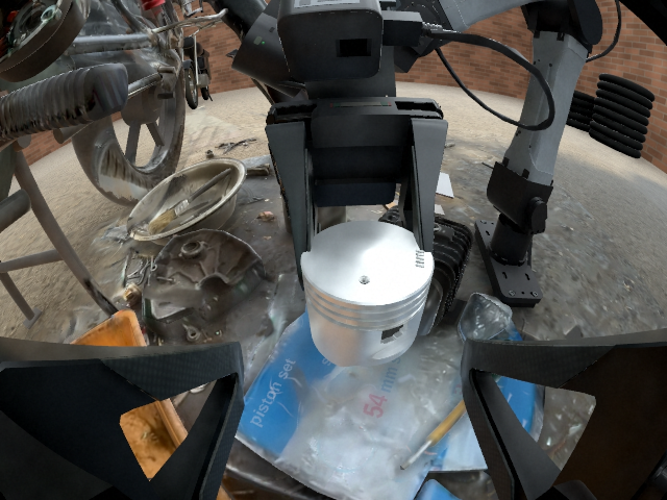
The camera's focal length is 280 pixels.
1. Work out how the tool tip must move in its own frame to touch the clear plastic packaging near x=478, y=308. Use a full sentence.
Using the gripper's own axes, the move from the fingertips to the clear plastic packaging near x=478, y=308 is 0.166 m right, 0.060 m down and 0.209 m forward.
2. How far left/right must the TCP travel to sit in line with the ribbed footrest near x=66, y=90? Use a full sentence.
The TCP must translate sideways to align with the ribbed footrest near x=66, y=90, by 0.138 m left.
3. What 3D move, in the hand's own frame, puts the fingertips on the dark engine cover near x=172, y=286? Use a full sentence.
Measured from the fingertips in the end effector's frame, the dark engine cover near x=172, y=286 lies 0.236 m left, 0.050 m down and 0.268 m forward.
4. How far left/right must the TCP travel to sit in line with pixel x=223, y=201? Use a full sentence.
The TCP must translate sideways to align with pixel x=223, y=201, by 0.197 m left.
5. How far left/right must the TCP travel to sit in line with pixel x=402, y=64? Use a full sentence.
The TCP must translate sideways to align with pixel x=402, y=64, by 0.045 m right.
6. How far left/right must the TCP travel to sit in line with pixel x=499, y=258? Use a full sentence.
The TCP must translate sideways to align with pixel x=499, y=258, by 0.243 m right.
